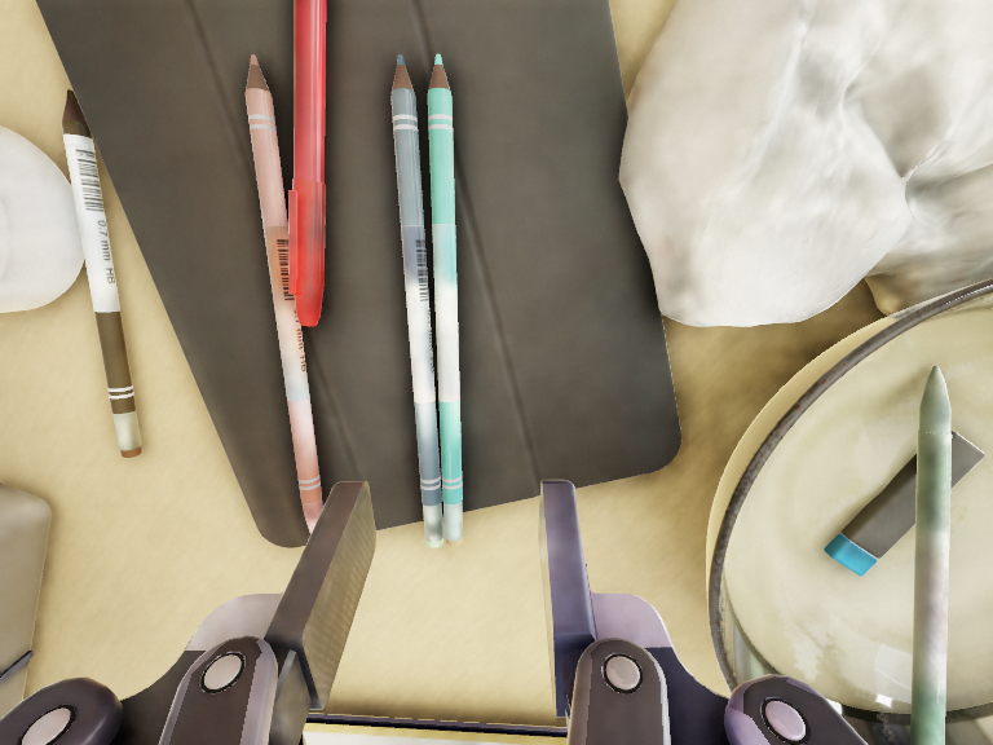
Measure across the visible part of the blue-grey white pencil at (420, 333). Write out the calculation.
Real span ≈ 18.7 cm
Edge pixels: (400, 54), (437, 546)
Span in pixels = sqrt((437 - 400)^2 + (546 - 54)^2) = 493 px
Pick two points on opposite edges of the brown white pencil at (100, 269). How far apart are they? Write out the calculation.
Real span ≈ 14.9 cm
Edge pixels: (69, 89), (134, 456)
Span in pixels = sqrt((134 - 69)^2 + (456 - 89)^2) = 373 px
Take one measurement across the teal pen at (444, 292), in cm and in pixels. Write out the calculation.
Real span ≈ 18.6 cm
Edge pixels: (438, 54), (451, 546)
Span in pixels = sqrt((451 - 438)^2 + (546 - 54)^2) = 492 px
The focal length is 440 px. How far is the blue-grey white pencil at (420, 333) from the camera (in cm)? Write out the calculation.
Depth = focal length * real span / span in pixels = 440 * 18.7 / 493 = 16.7 cm
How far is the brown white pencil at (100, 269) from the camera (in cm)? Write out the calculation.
Depth = focal length * real span / span in pixels = 440 * 14.9 / 373 = 17.6 cm
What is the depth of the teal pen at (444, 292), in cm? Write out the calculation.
Depth = focal length * real span / span in pixels = 440 * 18.6 / 492 = 16.6 cm
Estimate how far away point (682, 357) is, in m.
0.188
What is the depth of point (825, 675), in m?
0.188
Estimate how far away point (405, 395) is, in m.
0.182
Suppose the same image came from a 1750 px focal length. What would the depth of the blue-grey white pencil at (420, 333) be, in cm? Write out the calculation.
Depth = focal length * real span / span in pixels = 1750 * 18.7 / 493 = 66.4 cm
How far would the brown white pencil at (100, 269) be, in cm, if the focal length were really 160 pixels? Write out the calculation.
Depth = focal length * real span / span in pixels = 160 * 14.9 / 373 = 6.4 cm
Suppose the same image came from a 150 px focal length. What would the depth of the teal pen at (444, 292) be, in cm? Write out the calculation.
Depth = focal length * real span / span in pixels = 150 * 18.6 / 492 = 5.7 cm
